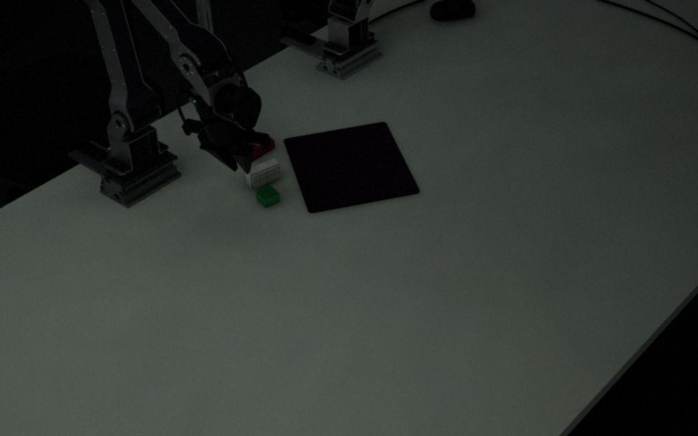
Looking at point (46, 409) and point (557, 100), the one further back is point (557, 100).
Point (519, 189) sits 202cm from the camera.
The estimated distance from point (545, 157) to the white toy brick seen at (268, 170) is 52cm.
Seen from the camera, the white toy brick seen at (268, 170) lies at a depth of 205cm.
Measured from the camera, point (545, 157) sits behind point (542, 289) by 30cm.
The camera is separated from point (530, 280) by 182cm.
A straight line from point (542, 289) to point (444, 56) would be 78cm long.
